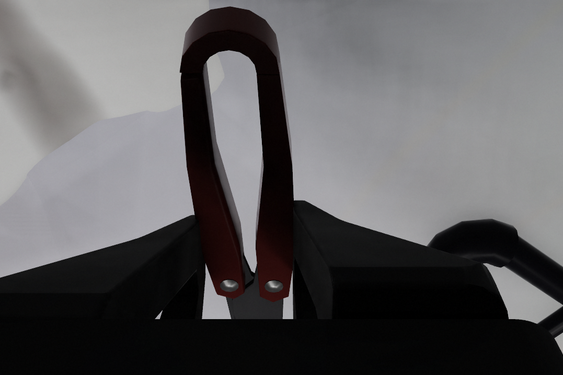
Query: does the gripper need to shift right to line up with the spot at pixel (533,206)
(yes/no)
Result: yes
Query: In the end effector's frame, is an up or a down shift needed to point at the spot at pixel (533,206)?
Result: down
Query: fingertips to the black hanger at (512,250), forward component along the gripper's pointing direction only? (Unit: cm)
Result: 3.8 centimeters
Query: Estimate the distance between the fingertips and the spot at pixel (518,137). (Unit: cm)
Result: 9.1 centimeters
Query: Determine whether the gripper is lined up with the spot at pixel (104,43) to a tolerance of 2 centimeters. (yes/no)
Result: no
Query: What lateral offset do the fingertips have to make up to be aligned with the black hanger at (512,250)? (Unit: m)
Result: right by 0.072 meters
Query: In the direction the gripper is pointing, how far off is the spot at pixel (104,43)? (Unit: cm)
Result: 6.8 centimeters
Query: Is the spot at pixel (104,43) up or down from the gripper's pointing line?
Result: up
